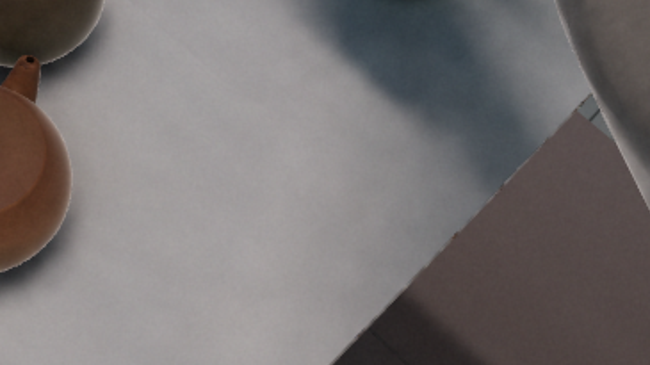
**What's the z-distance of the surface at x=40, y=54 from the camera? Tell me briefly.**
About 50.1 centimeters from the camera.

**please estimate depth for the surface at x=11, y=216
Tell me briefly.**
Approximately 44.3 centimeters.

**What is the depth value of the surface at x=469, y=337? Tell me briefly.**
About 137.2 centimeters from the camera.

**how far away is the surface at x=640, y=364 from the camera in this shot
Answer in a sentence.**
Its depth is about 141.7 centimeters.

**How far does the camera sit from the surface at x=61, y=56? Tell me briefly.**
51.2 centimeters from the camera.

